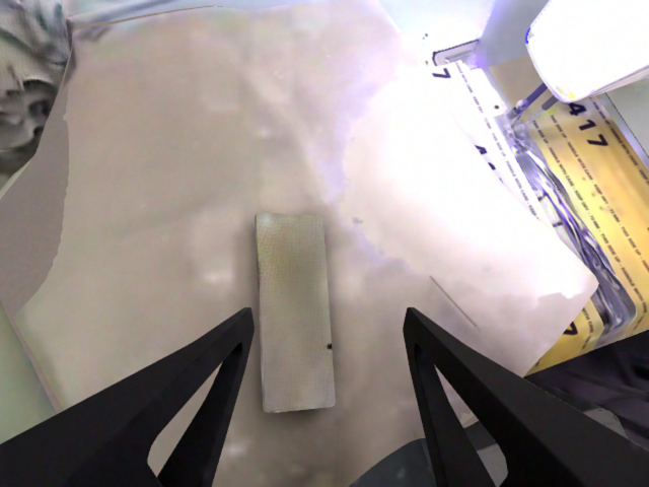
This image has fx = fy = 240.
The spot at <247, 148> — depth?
21.8 cm
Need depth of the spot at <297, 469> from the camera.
16.5 cm
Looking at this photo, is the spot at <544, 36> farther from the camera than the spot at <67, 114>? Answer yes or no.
no
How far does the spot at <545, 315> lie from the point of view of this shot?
17.8 cm
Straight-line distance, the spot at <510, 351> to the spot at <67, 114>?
44.5 cm
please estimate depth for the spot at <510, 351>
17.4 cm
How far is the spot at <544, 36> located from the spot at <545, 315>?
20.2 cm
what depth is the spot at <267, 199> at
20.7 cm
